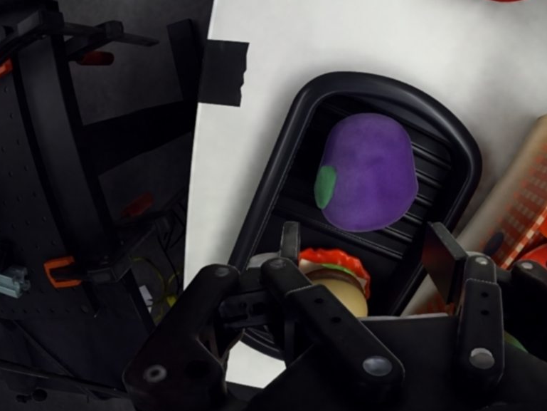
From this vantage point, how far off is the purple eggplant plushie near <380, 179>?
20.7 centimetres.
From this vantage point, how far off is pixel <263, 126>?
26.8 centimetres.
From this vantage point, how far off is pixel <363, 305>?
25.0 centimetres.
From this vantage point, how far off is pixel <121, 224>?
36.3 centimetres.
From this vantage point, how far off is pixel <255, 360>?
35.0 centimetres.
